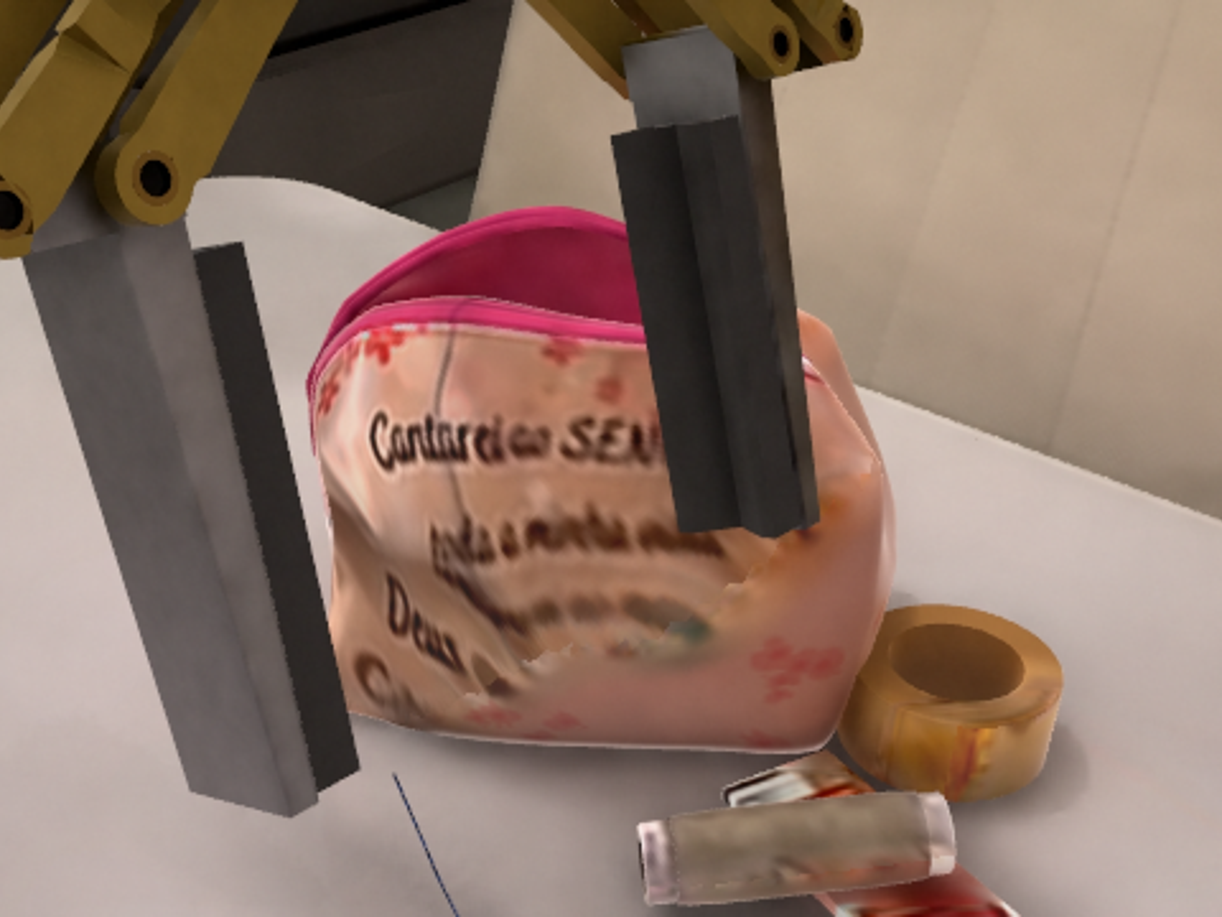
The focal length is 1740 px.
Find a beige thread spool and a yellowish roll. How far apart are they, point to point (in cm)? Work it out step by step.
Beige thread spool: at (897, 844), depth: about 32.2 cm
Yellowish roll: at (945, 686), depth: about 38.9 cm
Difference across the image: about 3.2 cm
Depth difference = 38.9 - 32.2 = 6.7 cm
Straight-line distance = sqrt(difference across the image^2 + depth difference^2) = sqrt(3.2^2 + 6.7^2) = 7.4 cm
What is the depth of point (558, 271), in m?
0.403
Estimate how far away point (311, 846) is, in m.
0.342
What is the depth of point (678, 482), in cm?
29.1
